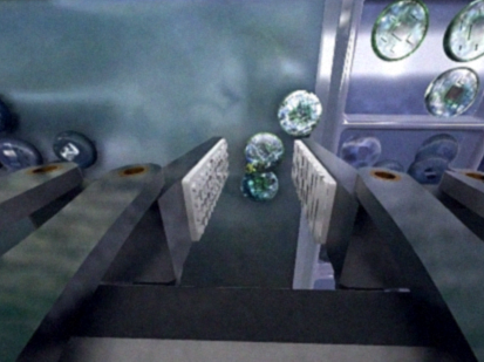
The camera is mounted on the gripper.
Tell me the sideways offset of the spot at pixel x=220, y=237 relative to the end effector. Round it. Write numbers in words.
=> Four centimetres left
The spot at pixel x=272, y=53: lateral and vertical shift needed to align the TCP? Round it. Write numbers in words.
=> One centimetre right, six centimetres up
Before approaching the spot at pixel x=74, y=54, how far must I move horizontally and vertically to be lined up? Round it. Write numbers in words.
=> Twelve centimetres left, six centimetres up
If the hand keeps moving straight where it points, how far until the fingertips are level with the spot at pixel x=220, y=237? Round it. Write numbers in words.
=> Four centimetres
